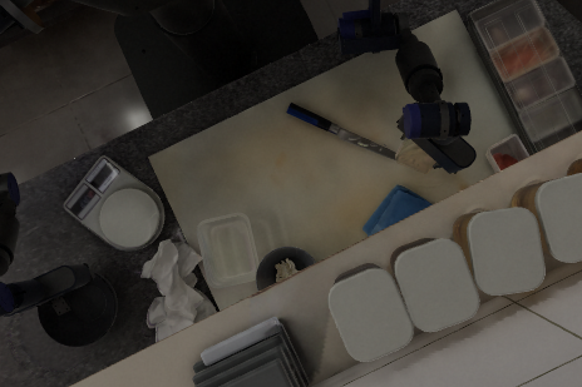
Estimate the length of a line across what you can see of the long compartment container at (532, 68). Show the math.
Real size ≈ 16.1 cm
Opposite edges: (495, 86), (563, 53)
Size in the image = sqrt((563 - 495)^2 + (86 - 53)^2) = 76 px
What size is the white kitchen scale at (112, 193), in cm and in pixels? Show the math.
Real size ≈ 22.5 cm
Opposite edges: (81, 179), (156, 237)
Size in the image = sqrt((156 - 81)^2 + (237 - 179)^2) = 95 px
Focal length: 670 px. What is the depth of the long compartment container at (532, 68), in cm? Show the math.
Depth = focal length * real size / size in the image = 670 * 16.1 / 76 = 141.9 cm
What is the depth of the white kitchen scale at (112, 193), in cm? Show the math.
Depth = focal length * real size / size in the image = 670 * 22.5 / 95 = 158.7 cm
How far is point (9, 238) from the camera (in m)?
1.26
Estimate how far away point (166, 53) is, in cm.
211.3
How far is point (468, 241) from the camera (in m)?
0.90
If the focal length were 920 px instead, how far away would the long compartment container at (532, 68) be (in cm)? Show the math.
Depth = focal length * real size / size in the image = 920 * 16.1 / 76 = 194.9 cm
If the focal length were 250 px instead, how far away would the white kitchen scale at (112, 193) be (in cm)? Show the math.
Depth = focal length * real size / size in the image = 250 * 22.5 / 95 = 59.2 cm
